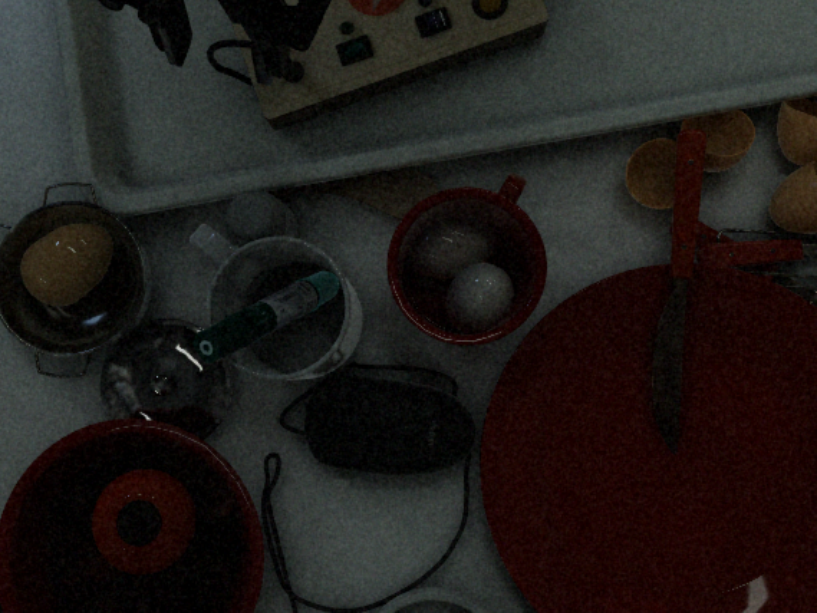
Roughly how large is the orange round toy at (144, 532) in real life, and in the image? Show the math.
Actual size ≈ 6.2 cm
Opposite edges: (144, 469), (144, 574)
Apparent size = 574 − 469 = 105 px
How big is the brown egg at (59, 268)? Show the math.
Actual size ≈ 6.0 cm
Opposite edges: (30, 291), (108, 232)
Apparent size = √((108 − 30)² + (291 − 232)²) = 98 px
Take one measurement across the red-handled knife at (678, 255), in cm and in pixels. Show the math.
Actual size ≈ 19.5 cm
Opposite edges: (662, 437), (691, 127)
Apparent size = √((691 − 662)² + (437 − 127)²) = 311 px
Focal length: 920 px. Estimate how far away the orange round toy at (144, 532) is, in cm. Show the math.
Depth = focal length × actual size ÷ apparent size = 920 × 6.2 ÷ 105 = 54.3 cm
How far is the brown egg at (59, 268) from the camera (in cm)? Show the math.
Depth = focal length × actual size ÷ apparent size = 920 × 6.0 ÷ 98 = 56.3 cm
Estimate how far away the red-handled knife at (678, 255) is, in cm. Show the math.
Depth = focal length × actual size ÷ apparent size = 920 × 19.5 ÷ 311 = 57.7 cm
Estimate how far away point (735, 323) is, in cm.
58.8
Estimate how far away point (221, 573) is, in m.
0.577
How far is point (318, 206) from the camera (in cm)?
62.4
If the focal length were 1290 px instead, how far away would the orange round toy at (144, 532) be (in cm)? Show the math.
Depth = focal length × actual size ÷ apparent size = 1290 × 6.2 ÷ 105 = 76.2 cm
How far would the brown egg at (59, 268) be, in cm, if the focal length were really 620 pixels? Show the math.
Depth = focal length × actual size ÷ apparent size = 620 × 6.0 ÷ 98 = 38.0 cm
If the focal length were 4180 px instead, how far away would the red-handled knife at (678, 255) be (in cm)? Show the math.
Depth = focal length × actual size ÷ apparent size = 4180 × 19.5 ÷ 311 = 262.1 cm
